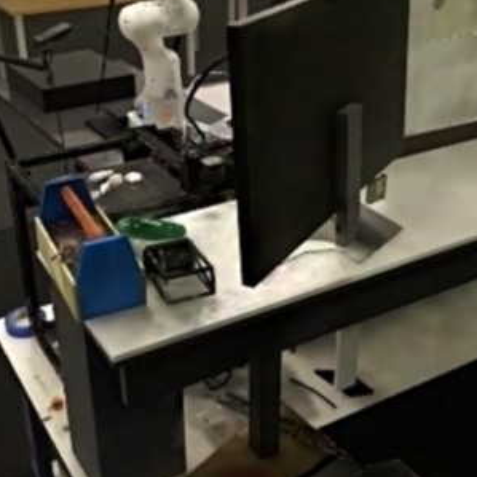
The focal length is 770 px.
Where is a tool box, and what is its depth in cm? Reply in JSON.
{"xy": [93, 272], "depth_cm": 114.2}
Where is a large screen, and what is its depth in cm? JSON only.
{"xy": [316, 93], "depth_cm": 118.3}
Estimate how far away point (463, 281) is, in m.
1.668
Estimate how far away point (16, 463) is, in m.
2.749
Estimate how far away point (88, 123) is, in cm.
263.2
